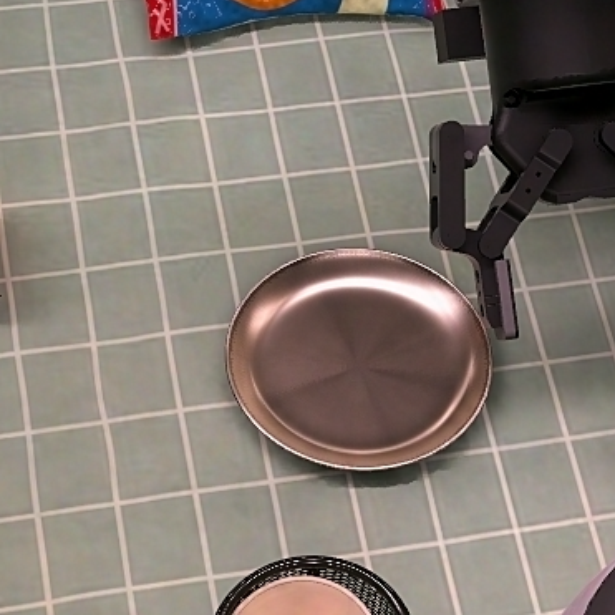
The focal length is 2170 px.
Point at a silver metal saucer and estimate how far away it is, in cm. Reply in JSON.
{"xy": [362, 352], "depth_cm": 114.4}
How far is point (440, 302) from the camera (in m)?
1.164
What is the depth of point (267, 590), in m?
0.962
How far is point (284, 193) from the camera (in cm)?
120.1
